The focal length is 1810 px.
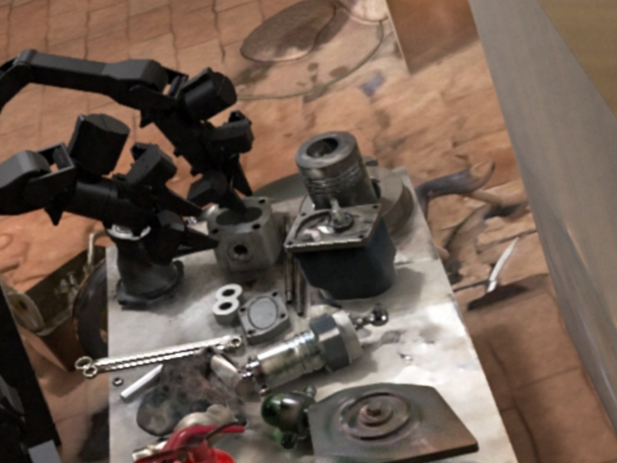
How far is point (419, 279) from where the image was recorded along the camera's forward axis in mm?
2642

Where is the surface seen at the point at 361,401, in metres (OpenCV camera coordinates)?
(0.066, 0.214, 2.286)

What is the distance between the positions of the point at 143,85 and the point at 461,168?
1017 mm

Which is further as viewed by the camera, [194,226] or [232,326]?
[194,226]

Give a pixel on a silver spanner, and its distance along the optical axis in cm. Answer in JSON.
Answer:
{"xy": [165, 352], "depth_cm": 264.5}

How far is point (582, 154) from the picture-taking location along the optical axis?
6.397 ft

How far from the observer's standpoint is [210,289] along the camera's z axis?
276.5cm

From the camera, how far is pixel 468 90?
383.7cm

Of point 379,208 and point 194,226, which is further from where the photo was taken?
point 194,226

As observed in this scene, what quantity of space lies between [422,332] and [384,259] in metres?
0.137

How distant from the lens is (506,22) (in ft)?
7.370

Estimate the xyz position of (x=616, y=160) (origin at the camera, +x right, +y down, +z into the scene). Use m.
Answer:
(0.288, -0.066, 1.710)

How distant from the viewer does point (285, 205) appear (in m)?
2.905

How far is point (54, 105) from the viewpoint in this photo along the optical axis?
448.2 cm

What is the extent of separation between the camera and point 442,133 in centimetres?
369.7

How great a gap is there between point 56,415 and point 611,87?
1776mm

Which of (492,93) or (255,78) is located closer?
(492,93)

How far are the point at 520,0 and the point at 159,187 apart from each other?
0.544m
